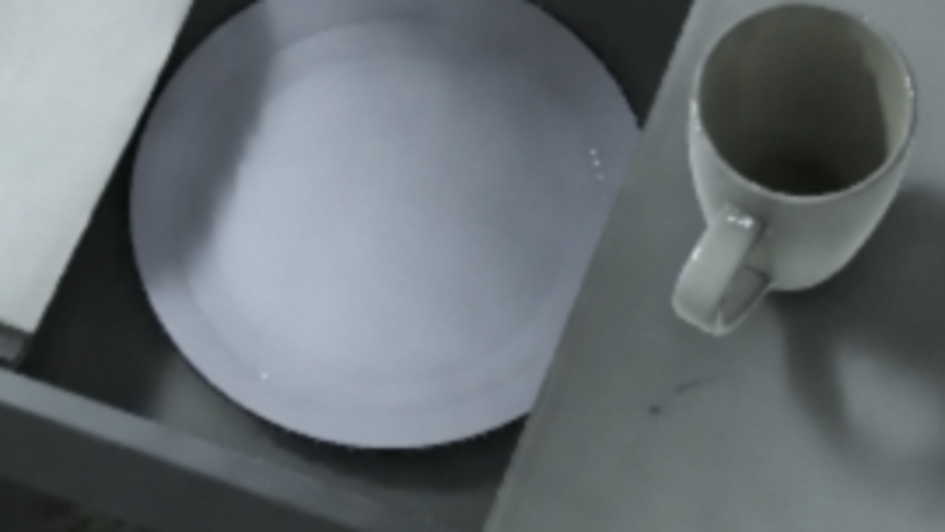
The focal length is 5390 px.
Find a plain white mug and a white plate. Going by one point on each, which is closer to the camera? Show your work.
Plain white mug: at (775, 183), depth: about 178.9 cm
White plate: at (365, 274), depth: about 199.8 cm
Depths: 178.9 < 199.8
Closer: plain white mug
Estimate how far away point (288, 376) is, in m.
1.983
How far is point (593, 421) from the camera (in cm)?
177.1
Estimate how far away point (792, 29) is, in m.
1.722
